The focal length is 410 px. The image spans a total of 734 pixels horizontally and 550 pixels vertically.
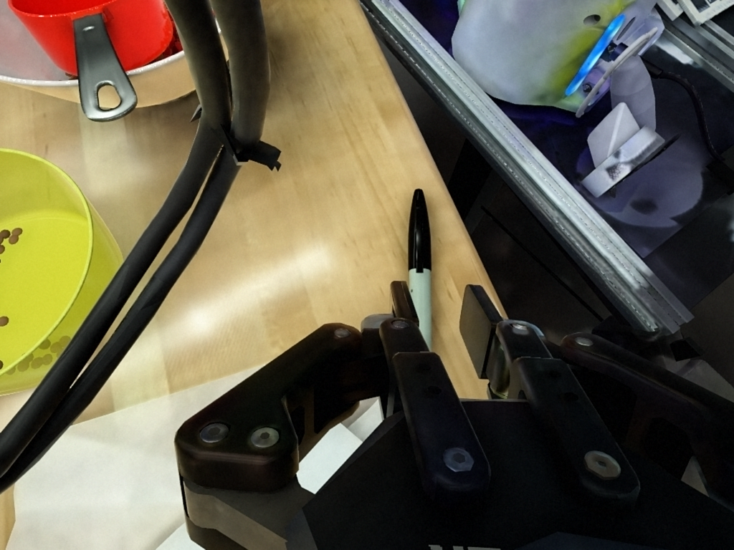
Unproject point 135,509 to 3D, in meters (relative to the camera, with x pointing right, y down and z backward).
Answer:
(-0.101, 0.102, -0.178)

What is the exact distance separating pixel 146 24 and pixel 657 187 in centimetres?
42.8

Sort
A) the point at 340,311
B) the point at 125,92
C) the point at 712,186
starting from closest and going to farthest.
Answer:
the point at 125,92, the point at 340,311, the point at 712,186

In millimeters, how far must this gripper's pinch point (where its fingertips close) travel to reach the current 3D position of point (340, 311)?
64

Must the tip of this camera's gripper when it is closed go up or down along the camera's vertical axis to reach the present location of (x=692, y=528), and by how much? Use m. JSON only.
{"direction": "down", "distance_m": 0.030}

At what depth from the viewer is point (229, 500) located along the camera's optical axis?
0.251ft

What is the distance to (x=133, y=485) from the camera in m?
0.181

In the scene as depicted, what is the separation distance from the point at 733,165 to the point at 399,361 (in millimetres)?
448

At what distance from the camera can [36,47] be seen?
9.32 inches

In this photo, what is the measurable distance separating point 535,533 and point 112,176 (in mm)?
273

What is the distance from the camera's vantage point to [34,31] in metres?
0.206

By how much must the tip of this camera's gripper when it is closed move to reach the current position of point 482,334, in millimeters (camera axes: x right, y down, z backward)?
(13, 8, 29)

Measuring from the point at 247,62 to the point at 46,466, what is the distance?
0.725ft

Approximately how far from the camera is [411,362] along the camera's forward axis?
0.323ft

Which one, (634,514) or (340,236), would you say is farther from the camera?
(340,236)

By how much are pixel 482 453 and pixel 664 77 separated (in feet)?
1.334

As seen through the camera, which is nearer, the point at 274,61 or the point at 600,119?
the point at 274,61

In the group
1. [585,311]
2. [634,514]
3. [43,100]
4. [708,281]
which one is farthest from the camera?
[585,311]

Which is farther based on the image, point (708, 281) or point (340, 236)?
point (708, 281)

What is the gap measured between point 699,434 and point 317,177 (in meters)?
0.212

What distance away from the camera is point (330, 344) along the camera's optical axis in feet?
0.370

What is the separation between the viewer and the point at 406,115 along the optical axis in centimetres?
26.8

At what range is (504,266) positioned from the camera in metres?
1.247

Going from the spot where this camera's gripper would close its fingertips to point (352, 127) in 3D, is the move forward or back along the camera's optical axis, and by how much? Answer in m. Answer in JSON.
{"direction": "forward", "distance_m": 0.091}

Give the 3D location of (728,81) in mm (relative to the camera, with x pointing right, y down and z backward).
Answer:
(376, -201, -425)

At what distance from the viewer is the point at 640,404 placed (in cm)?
10.6

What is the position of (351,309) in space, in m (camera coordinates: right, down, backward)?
(-0.008, 0.019, -0.220)
